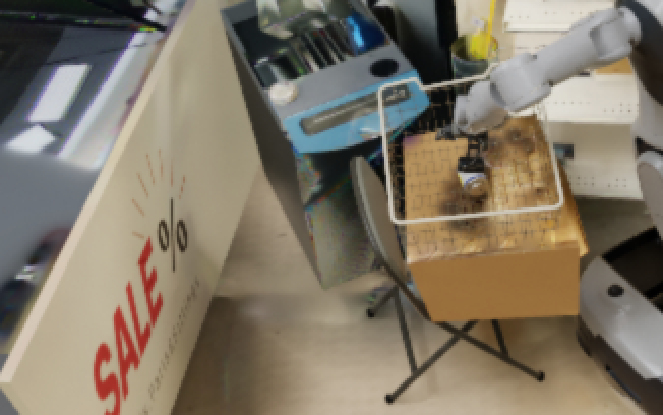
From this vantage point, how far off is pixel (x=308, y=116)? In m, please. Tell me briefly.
3.12 metres.

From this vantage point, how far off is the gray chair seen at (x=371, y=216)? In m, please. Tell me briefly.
2.84 metres.

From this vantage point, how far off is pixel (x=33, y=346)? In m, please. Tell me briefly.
2.63 metres.

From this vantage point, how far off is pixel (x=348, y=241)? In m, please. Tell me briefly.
3.55 metres.

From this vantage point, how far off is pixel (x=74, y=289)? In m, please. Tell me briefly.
2.82 metres.

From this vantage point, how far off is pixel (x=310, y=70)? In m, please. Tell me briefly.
3.32 metres.

